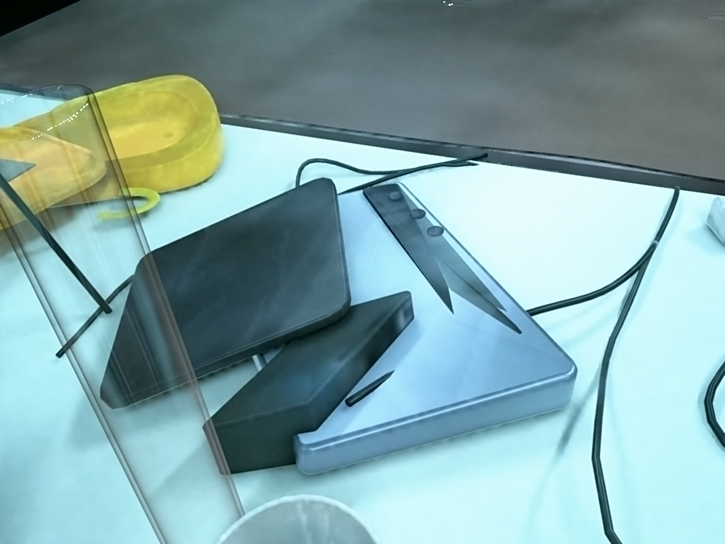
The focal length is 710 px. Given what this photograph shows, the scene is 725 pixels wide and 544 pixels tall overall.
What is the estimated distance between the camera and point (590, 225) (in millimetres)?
474

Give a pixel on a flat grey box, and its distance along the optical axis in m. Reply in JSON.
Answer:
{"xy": [503, 357], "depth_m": 0.357}

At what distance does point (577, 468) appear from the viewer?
0.328 meters

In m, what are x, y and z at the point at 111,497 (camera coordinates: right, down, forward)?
(-0.124, 0.111, 0.352)

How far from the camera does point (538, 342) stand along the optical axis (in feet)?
1.185

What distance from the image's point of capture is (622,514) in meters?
0.307

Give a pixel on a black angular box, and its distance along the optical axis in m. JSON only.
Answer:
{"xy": [297, 395], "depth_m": 0.336}

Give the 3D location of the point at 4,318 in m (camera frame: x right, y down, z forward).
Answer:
(-0.243, 0.032, 0.483)

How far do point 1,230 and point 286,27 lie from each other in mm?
440

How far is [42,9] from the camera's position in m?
1.063

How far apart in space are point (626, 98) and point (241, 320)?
39.4 centimetres

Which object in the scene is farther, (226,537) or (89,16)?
(89,16)

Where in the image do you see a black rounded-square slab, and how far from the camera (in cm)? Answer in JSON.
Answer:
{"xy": [211, 287], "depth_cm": 42.4}

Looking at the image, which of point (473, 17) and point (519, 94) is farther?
point (473, 17)

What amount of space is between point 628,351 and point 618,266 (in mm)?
74

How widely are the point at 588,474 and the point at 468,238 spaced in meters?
0.197

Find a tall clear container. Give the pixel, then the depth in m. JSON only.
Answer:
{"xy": [178, 485], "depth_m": 0.217}

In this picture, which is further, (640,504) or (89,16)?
(89,16)

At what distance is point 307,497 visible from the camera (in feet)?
0.746

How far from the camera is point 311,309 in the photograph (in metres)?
0.381

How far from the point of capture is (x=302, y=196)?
47.2cm
